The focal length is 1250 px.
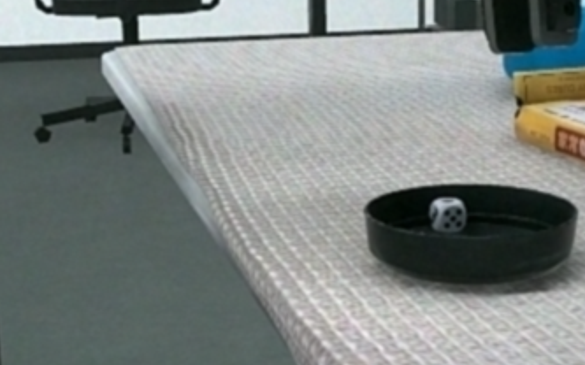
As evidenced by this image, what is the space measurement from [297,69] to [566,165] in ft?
1.260

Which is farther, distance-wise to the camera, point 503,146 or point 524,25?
point 503,146

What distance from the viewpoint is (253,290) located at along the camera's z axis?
48.4cm

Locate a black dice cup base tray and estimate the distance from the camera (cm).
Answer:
(547, 232), 44.0 cm

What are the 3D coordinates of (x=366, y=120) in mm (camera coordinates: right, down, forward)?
(45, -38, 765)

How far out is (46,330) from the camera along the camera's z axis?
2.408m

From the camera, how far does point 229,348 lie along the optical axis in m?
2.289

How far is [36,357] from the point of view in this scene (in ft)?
7.463

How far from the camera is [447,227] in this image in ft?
1.628

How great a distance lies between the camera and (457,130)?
72.6 cm

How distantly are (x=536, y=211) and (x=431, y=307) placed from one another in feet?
0.312

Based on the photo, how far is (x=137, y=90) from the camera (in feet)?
2.974

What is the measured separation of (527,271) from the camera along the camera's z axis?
441 millimetres

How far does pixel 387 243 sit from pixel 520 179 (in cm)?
17.0

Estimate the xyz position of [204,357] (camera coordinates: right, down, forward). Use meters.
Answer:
(-0.156, 0.313, 2.250)

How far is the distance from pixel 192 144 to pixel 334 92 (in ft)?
0.633
